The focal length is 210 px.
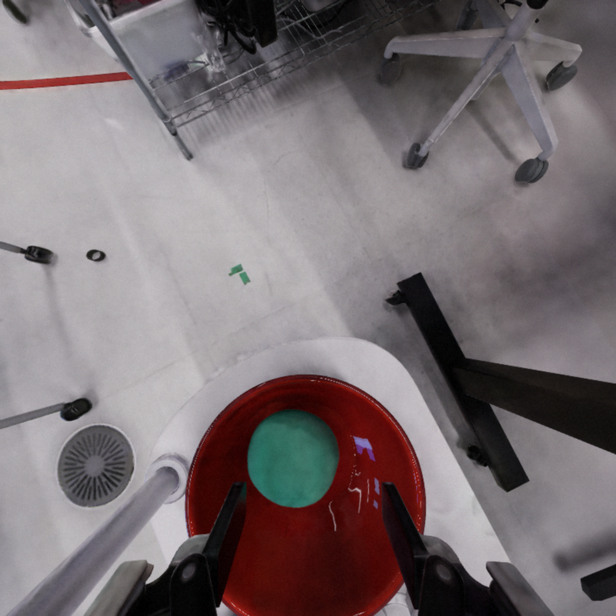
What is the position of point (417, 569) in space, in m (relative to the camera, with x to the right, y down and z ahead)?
(0.043, 0.103, 0.082)

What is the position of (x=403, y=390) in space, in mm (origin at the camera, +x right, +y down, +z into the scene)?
(100, 86, 219)

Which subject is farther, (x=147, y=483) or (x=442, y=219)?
(x=442, y=219)

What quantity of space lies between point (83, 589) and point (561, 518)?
1065mm

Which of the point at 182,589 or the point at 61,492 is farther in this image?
the point at 61,492

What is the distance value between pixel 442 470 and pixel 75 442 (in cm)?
95.9

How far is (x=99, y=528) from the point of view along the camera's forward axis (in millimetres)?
143

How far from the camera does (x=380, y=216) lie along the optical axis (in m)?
0.700

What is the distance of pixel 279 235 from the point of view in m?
0.695

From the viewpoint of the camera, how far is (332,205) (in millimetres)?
706

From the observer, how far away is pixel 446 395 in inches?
24.92

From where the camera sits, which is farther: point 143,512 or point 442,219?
point 442,219

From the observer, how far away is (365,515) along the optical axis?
166mm

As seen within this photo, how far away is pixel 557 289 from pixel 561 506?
0.636 m

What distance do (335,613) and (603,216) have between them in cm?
122.5

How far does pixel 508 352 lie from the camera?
646 mm

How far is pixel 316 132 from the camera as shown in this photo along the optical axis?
0.738 m

